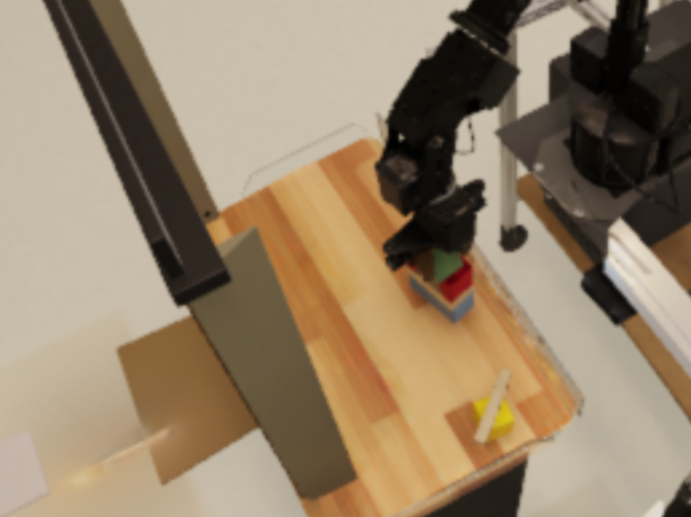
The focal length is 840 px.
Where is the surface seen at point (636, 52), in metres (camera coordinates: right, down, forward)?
(0.251, -0.173, 0.675)

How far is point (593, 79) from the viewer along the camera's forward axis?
735 mm

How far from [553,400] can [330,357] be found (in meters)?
0.210

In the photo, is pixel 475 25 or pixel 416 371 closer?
pixel 475 25

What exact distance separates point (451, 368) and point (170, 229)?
15.72 inches

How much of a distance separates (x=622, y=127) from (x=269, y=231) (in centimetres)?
37.4

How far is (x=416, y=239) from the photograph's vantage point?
650 millimetres

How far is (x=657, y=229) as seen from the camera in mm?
1177

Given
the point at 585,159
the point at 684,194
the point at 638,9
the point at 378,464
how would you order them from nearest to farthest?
the point at 638,9, the point at 378,464, the point at 585,159, the point at 684,194

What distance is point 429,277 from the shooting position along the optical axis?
0.697 metres

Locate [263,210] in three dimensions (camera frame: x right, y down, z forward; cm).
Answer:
(-8.7, -5.1, 89.2)

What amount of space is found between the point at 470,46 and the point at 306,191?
39.0 centimetres

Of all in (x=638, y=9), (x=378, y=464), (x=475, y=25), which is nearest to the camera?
(x=475, y=25)

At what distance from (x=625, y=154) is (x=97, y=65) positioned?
0.477m

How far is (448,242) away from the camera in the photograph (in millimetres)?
628

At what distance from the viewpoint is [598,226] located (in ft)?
2.517

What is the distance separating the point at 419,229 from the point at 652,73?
25.4 centimetres

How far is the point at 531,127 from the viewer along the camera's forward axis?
0.845 metres

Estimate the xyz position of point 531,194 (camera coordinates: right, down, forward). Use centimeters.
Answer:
(29.4, -10.0, 130.3)

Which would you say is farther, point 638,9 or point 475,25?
point 638,9

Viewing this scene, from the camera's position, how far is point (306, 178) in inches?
35.73

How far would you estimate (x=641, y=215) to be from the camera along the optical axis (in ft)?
3.673

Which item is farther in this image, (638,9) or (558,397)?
(558,397)
